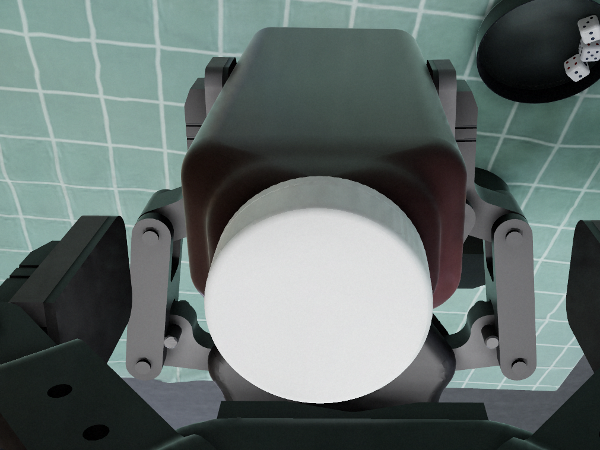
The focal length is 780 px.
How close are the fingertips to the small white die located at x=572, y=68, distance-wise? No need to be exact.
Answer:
Something like 36 cm.
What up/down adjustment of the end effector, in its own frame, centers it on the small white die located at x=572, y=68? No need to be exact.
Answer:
The TCP, moving up or down in gripper coordinates to center on the small white die located at x=572, y=68, needs to go 3 cm down.
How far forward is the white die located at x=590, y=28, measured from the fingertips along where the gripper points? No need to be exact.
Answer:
The white die located at x=590, y=28 is 31 cm ahead.
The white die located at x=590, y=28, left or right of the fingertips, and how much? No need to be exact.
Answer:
14 cm to the right to line up with the white die located at x=590, y=28.
